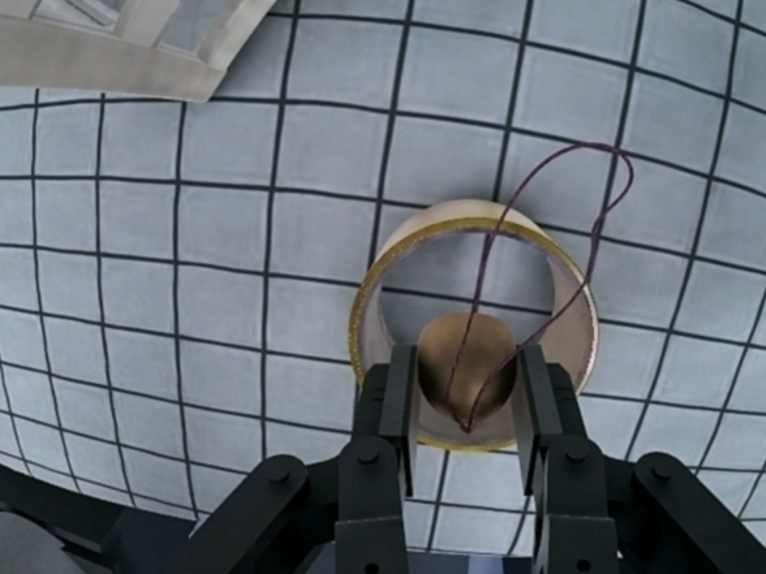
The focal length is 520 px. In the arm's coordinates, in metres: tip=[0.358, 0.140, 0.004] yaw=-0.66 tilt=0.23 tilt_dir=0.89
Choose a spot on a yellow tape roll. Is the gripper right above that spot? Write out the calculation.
Yellow tape roll: at (368, 344)
Spot straight below the gripper: (459, 291)
Offset right in the picture ≈ -0.035 m
Offset up in the picture ≈ -0.007 m
Picture right, in the arm's axes = (cos(yaw), sin(yaw)) = (cos(-0.66), sin(-0.66)) = (0.790, -0.613)
Picture up, in the arm's axes = (-sin(yaw), cos(yaw)) = (0.613, 0.790)
Move = offset right × picture right + offset up × picture up = -0.035 × (0.790, -0.613) + (-0.007) × (0.613, 0.790) = (-0.032, 0.016) m
Goal = tip + move = (0.358, 0.140) + (-0.032, 0.016) = (0.326, 0.156) m
Distance to move = √((-0.032)² + 0.016²) = 0.036 m
Lined up (within 0.02 m)? 0.036 ≥ 0.02, so no
